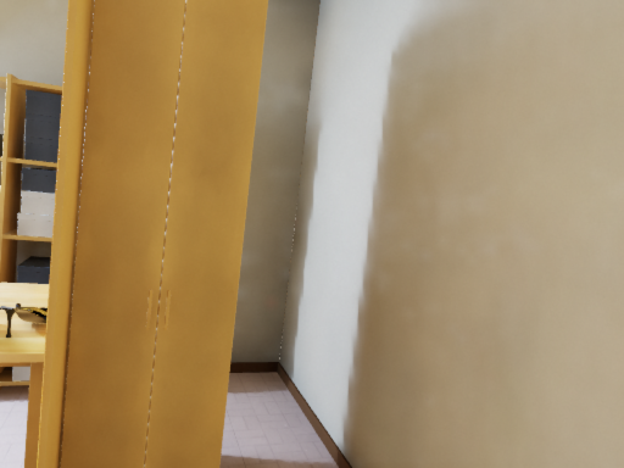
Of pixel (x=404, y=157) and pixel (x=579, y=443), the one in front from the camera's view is pixel (x=579, y=443).
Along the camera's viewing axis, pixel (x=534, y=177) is 4.2 ft out.
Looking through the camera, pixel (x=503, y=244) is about 4.5 ft away.
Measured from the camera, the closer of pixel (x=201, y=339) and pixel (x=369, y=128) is pixel (x=201, y=339).
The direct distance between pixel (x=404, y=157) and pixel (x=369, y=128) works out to 1.3 ft.
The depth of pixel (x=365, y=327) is 7.1 ft.
